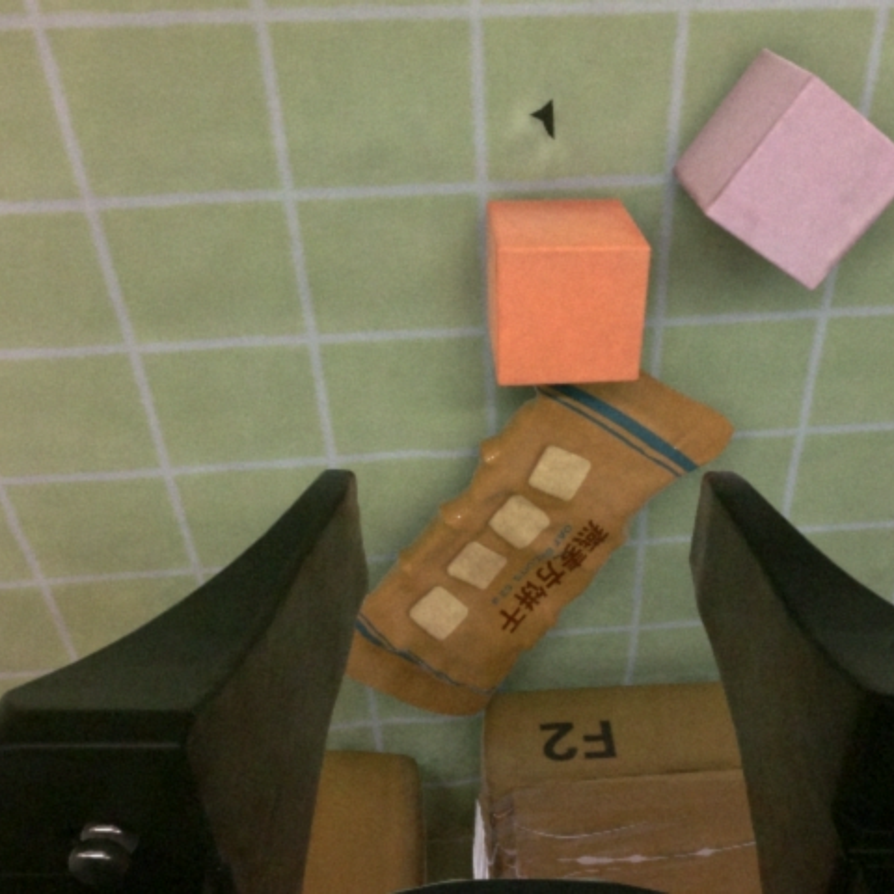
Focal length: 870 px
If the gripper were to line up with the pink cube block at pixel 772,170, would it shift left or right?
right

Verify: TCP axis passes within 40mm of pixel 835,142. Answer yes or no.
No

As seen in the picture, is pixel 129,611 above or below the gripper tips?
Below

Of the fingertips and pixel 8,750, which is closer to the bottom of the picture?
Pixel 8,750

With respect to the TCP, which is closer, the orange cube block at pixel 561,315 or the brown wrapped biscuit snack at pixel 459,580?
orange cube block

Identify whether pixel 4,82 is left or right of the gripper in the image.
left

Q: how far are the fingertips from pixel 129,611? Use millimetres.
190

